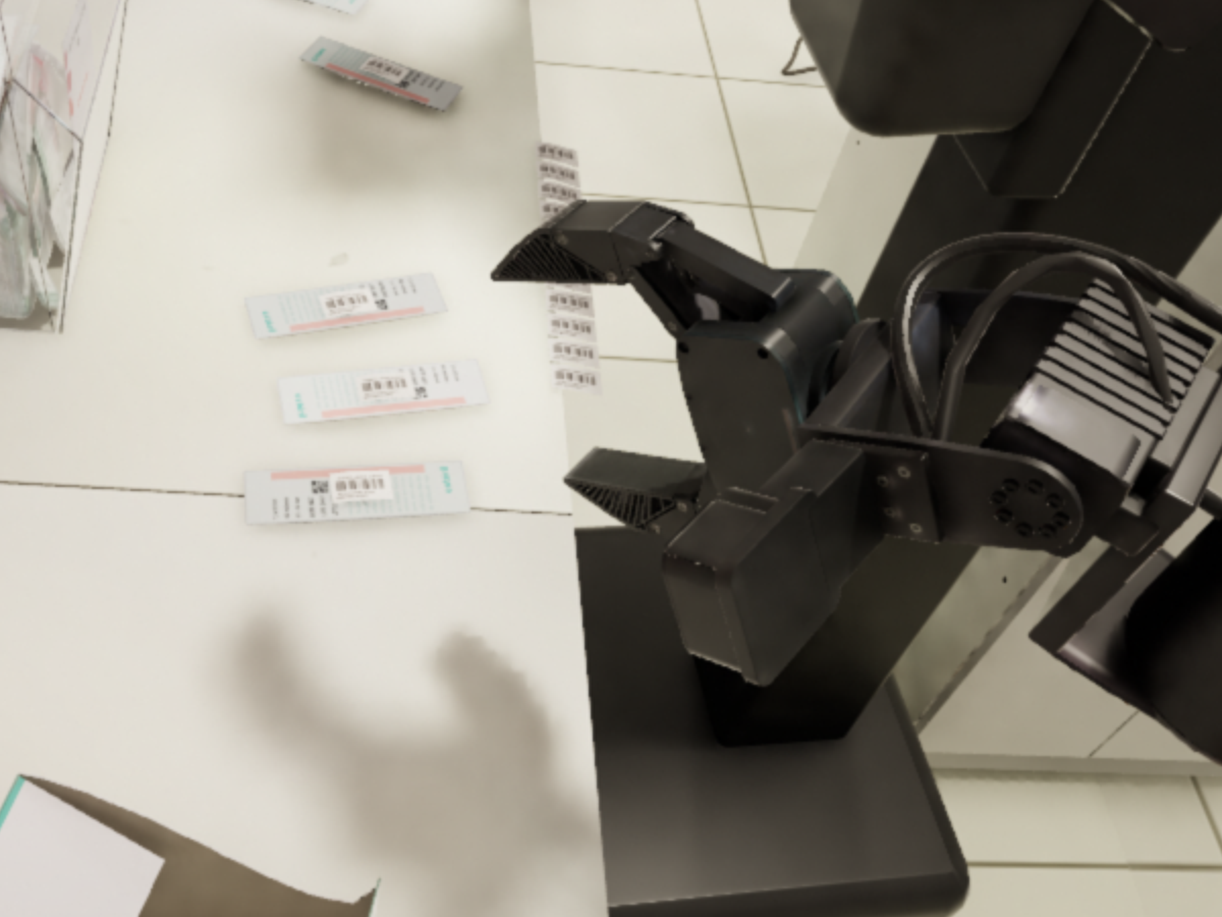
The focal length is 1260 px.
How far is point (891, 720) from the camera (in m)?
1.650
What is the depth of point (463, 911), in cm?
56.7
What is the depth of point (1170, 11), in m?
0.545
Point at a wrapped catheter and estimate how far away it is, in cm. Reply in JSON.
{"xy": [420, 494], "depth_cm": 70.7}
